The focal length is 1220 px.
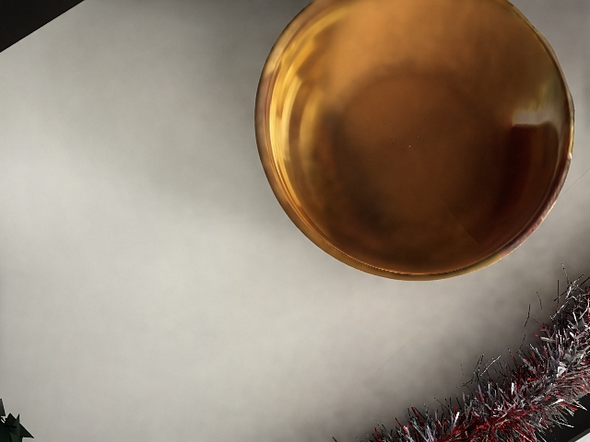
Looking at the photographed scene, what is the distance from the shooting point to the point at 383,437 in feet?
4.010

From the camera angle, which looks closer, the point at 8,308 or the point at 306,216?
the point at 306,216

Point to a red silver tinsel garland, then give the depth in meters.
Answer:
[479, 427], 1.191 meters

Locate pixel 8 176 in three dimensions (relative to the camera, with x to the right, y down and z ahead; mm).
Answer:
(-307, -48, 1305)

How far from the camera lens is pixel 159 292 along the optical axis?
1.277 m

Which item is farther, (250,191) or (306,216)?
(250,191)

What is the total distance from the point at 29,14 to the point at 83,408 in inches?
46.94

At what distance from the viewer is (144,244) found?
1.284 m

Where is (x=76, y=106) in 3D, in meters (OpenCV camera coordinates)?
(-0.236, -0.124, 1.309)

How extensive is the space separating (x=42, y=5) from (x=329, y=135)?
1168 millimetres

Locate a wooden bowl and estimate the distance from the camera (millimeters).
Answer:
(389, 94), 1271 millimeters

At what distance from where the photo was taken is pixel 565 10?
4.199 feet

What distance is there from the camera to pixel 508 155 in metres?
1.237

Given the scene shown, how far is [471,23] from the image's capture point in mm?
1206

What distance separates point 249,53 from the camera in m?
1.301

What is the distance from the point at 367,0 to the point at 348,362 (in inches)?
14.47

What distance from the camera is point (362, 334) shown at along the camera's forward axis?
49.40 inches

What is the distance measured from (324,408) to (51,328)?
0.299 metres
